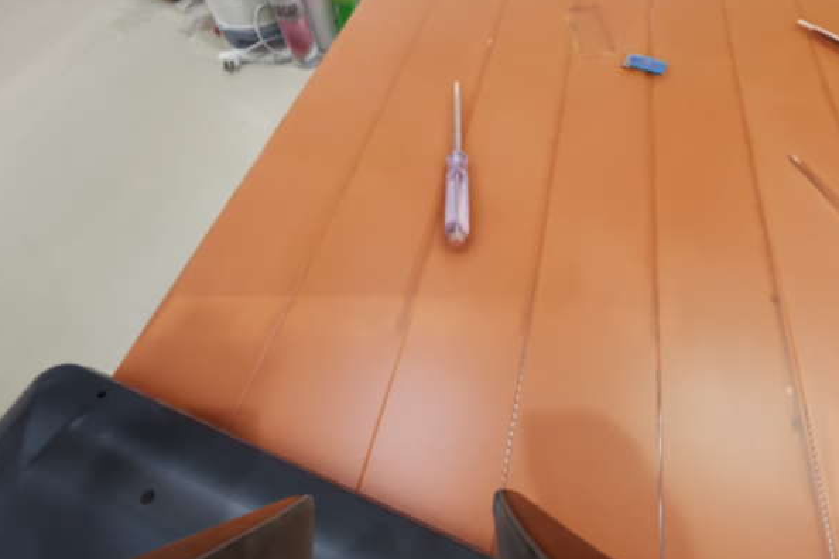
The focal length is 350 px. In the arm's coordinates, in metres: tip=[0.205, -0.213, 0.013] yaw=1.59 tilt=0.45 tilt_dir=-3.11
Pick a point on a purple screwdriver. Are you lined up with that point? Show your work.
Purple screwdriver: at (458, 205)
Spot straight below the gripper: (425, 482)
Gap right in the image: about 0.015 m
Gap up in the image: about 0.125 m
Image right, in the arm's axes = (cos(yaw), sin(yaw)) = (cos(1.59), sin(1.59)) = (-0.019, 1.000)
Image up, in the arm's axes = (-sin(yaw), cos(yaw)) = (-1.000, -0.019)
Move = gap right * image right + gap up * image up = 0.015 * (-0.019, 1.000) + 0.125 * (-1.000, -0.019) = (-0.125, 0.013) m
New position = tip + move = (0.205, -0.213) + (-0.125, 0.013) = (0.080, -0.200) m
Length of the move = sqrt((-0.125)^2 + 0.013^2) = 0.126 m
Lined up (within 0.02 m)? 0.126 >= 0.02, so no
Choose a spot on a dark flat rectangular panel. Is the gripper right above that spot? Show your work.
Dark flat rectangular panel: at (100, 374)
Spot straight below the gripper: (425, 482)
Gap right in the image: about -0.140 m
Gap up in the image: about 0.041 m
Image right, in the arm's axes = (cos(yaw), sin(yaw)) = (cos(1.59), sin(1.59)) = (-0.019, 1.000)
Image up, in the arm's axes = (-sin(yaw), cos(yaw)) = (-1.000, -0.019)
Move = gap right * image right + gap up * image up = -0.140 * (-0.019, 1.000) + 0.041 * (-1.000, -0.019) = (-0.038, -0.141) m
New position = tip + move = (0.205, -0.213) + (-0.038, -0.141) = (0.167, -0.354) m
Length of the move = sqrt((-0.038)^2 + (-0.141)^2) = 0.146 m
Lined up (within 0.02 m)? 0.146 >= 0.02, so no
